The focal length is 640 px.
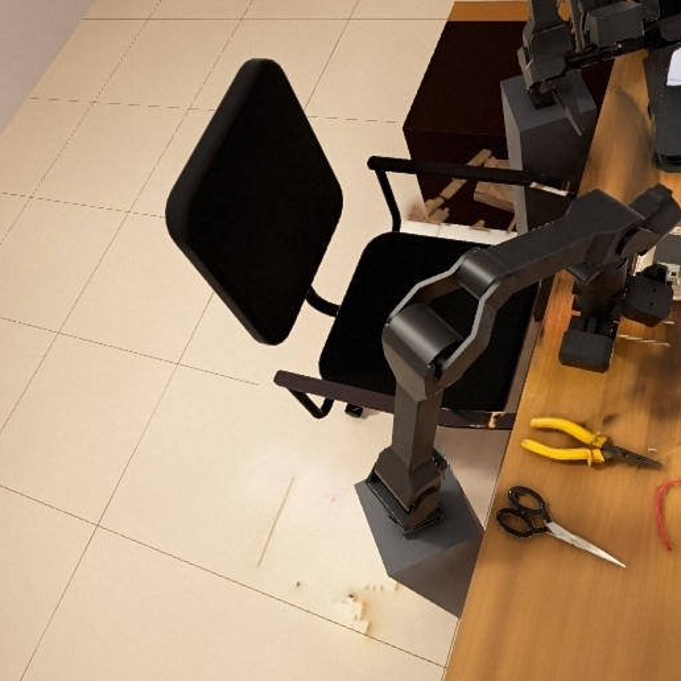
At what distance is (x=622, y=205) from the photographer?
67.0 cm

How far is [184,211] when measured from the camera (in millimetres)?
965

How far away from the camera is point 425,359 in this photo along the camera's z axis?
583 mm

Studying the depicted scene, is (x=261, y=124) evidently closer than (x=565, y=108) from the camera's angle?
No

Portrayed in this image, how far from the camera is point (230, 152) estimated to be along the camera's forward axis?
102.3 cm

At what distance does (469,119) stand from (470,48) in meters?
0.268

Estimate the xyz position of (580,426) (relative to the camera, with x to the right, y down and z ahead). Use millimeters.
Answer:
(329, 119, 875)

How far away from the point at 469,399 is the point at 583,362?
46.0 centimetres

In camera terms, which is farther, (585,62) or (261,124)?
(261,124)

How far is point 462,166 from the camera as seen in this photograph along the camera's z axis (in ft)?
4.253

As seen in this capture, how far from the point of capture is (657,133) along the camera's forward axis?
3.385 ft

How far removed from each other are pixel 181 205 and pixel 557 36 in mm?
662

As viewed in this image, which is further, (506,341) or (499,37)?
(499,37)

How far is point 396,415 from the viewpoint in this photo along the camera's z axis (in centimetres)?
71.3

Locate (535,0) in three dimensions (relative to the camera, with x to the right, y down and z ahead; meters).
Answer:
(0.310, -0.541, 1.016)

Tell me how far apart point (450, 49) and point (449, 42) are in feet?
0.093

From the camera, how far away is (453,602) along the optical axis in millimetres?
1255
